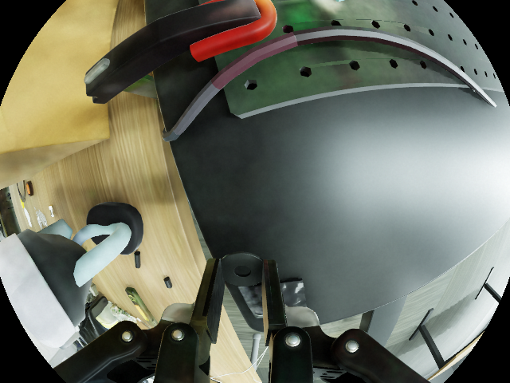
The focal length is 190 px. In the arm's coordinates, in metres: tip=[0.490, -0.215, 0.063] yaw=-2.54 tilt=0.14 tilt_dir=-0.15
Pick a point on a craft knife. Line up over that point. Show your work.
Craft knife: pixel (146, 314)
Where the gripper would land: (248, 250)
Offset right in the image ~ -0.219 m
Offset up in the image ~ -0.244 m
Image right, in the arm's axes = (cos(yaw), sin(yaw)) = (cos(-2.54), sin(-2.54)) = (-0.824, -0.566)
Image up, in the arm's axes = (-sin(yaw), cos(yaw)) = (0.566, -0.824)
Move = offset right * image right + offset up * image up = -0.219 * (-0.824, -0.566) + (-0.244) * (0.566, -0.824) = (0.042, 0.325) m
Goal = tip + move = (0.490, -0.215) + (0.042, 0.325) = (0.532, 0.110) m
Distance to move = sqrt(0.042**2 + 0.325**2) = 0.328 m
Lined up to begin with (within 0.02 m)? 0.328 >= 0.02, so no
